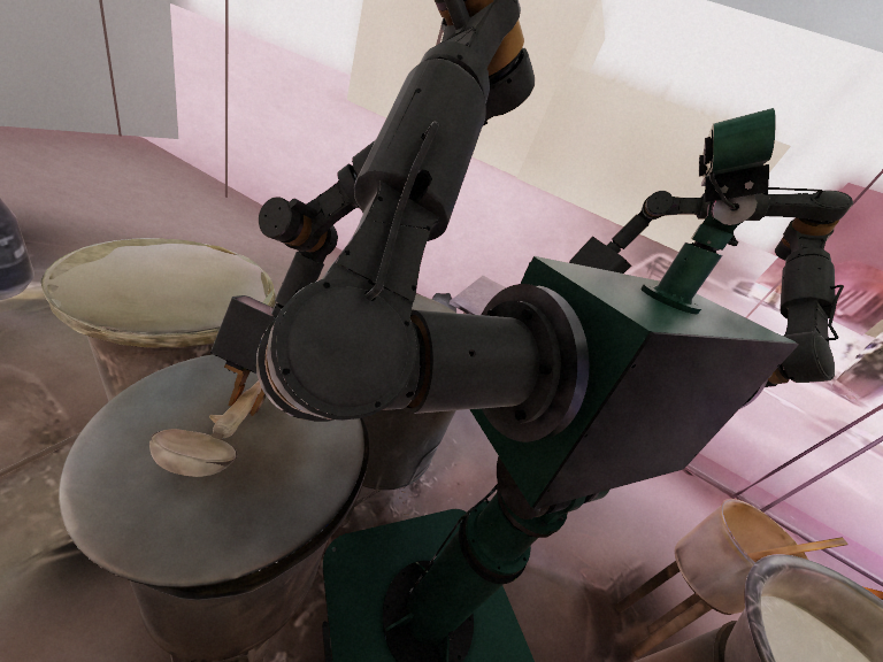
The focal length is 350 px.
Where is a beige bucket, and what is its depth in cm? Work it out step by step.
Pixel: (749, 531)
Edges: (696, 593), (762, 512)
Apparent span = sqrt((762 - 696)^2 + (593 - 512)^2) = 104 px
Real span ≈ 33.5 cm
Distance from the camera = focal length * real span / apparent span = 350 * 33.5 / 104 = 112.7 cm
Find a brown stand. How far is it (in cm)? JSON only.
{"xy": [692, 613], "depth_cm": 110.6}
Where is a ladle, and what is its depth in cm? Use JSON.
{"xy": [199, 460], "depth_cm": 39.1}
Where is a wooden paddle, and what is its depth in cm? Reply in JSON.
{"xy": [755, 556], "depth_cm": 108.0}
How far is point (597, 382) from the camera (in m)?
0.33
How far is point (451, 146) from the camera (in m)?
0.25
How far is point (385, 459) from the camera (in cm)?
98.2
